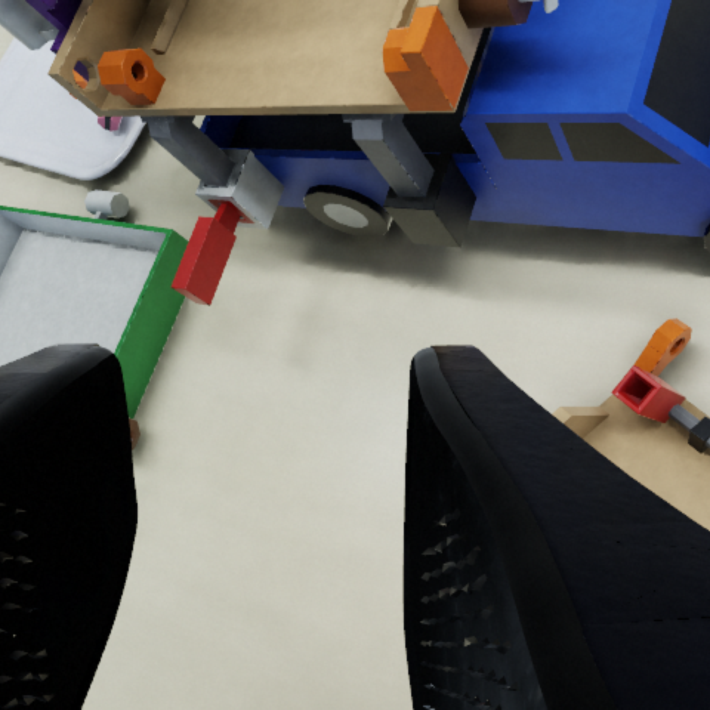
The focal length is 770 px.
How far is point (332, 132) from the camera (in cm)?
35.3
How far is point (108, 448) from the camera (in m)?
0.067
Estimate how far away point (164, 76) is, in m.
0.306
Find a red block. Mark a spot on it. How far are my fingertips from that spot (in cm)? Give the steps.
Where the fingertips would meet: at (267, 425), depth ≈ 7.3 cm
Red block: at (206, 252), depth ≈ 33.8 cm
Forward = object depth − fingertip depth = 33.8 − 7.3 = 26.5 cm
Right of the fingertips ≈ -5.9 cm
Down from the fingertips ≈ -5.2 cm
Distance = √(forward² + right² + down²) = √(26.5² + (-5.9)² + (-5.2)²) = 27.6 cm
